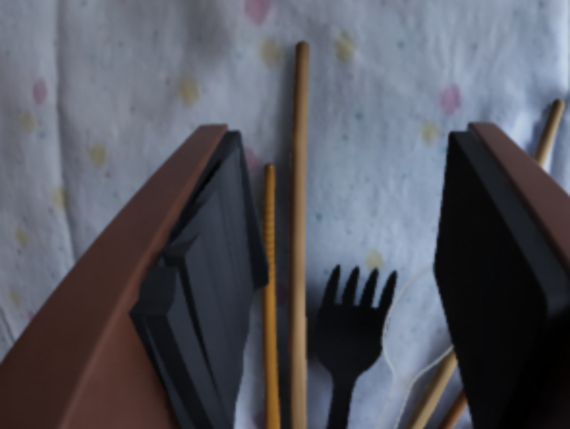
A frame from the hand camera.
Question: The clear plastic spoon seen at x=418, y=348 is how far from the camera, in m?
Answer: 0.167 metres

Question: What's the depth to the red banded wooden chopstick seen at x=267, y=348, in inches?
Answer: 6.7 inches

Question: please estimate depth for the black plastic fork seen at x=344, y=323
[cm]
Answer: 16.7 centimetres

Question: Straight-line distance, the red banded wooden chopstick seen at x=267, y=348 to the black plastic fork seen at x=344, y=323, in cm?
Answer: 3.2 centimetres

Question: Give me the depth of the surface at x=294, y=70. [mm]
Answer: 135 millimetres

